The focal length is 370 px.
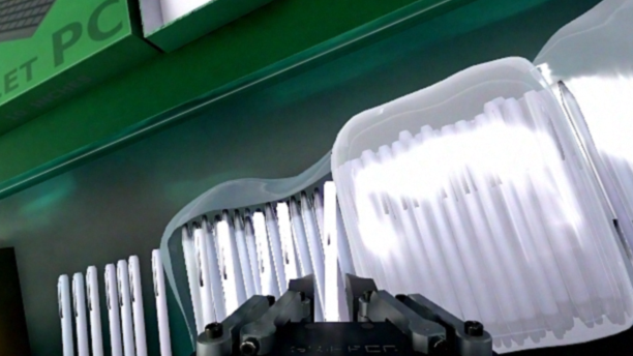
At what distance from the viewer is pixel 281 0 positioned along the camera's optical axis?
317mm

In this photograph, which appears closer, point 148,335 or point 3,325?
point 148,335

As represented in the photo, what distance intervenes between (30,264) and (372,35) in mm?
393

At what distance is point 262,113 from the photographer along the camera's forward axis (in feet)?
0.995

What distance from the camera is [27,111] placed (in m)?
0.382

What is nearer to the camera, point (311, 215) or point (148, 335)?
point (311, 215)

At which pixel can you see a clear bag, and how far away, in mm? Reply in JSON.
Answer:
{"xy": [452, 152], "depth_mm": 194}

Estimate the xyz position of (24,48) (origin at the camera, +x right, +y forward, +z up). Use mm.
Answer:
(-289, 364, 128)

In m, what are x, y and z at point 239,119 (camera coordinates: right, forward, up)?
(-0.064, 0.309, 0.049)

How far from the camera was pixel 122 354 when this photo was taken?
332mm

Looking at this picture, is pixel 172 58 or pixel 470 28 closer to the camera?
pixel 470 28

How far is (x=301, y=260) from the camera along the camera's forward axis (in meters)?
0.244

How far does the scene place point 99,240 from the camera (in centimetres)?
34.7

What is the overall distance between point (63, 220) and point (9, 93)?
13.5 cm

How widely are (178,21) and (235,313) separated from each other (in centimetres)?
27.2

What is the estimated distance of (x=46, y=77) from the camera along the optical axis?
1.134 feet

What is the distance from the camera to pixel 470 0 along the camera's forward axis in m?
0.257

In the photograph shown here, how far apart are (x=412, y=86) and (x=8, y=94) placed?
38.1 centimetres
